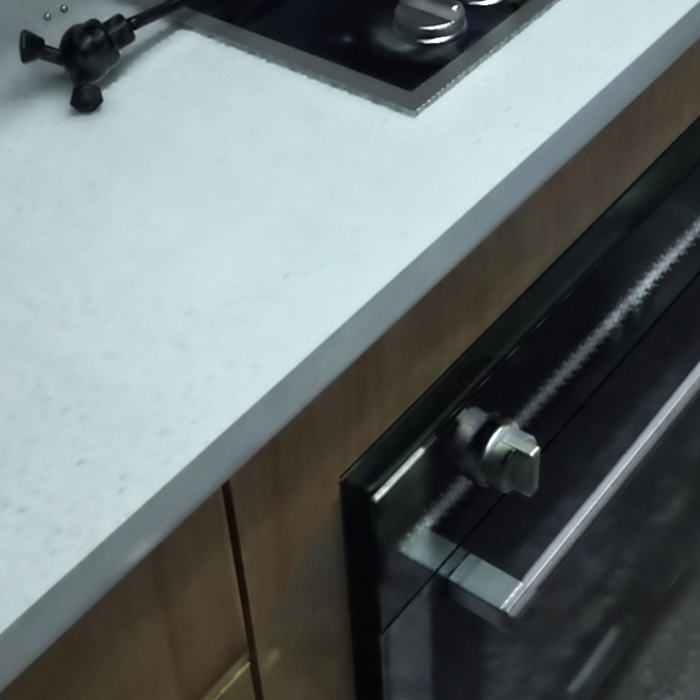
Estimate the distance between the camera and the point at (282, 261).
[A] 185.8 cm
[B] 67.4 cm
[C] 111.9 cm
B
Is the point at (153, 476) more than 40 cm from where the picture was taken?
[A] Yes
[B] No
A
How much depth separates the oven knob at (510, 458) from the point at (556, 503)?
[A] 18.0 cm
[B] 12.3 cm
A
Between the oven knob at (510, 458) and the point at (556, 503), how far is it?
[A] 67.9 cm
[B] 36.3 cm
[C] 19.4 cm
C
